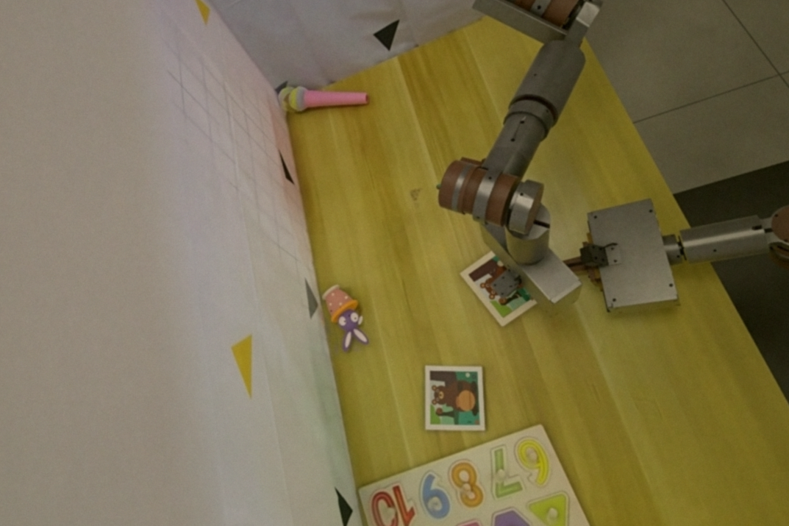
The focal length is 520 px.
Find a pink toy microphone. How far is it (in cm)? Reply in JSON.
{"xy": [296, 101], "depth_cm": 108.4}
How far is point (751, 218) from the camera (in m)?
0.65
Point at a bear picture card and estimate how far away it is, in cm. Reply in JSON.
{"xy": [448, 404], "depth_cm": 79.6}
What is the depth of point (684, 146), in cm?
152.4
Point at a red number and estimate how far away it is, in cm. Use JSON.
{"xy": [397, 514], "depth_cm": 76.0}
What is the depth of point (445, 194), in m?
0.56
